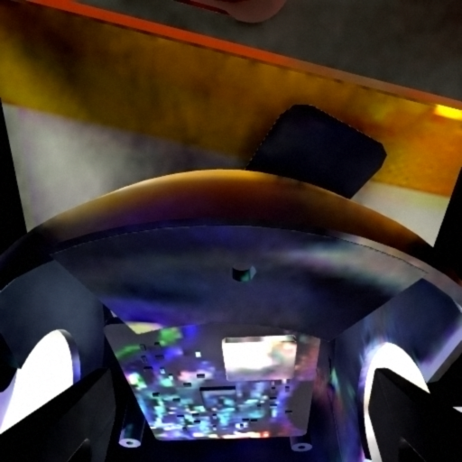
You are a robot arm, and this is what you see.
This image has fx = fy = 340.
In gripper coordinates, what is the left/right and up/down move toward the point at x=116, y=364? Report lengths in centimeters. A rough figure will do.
4 left and 1 down
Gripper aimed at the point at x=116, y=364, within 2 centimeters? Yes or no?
no
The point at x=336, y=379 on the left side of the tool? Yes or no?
no
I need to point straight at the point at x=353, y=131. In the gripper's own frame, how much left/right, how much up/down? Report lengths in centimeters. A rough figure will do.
2 right and 6 up
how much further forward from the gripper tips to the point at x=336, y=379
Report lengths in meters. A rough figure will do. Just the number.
0.02
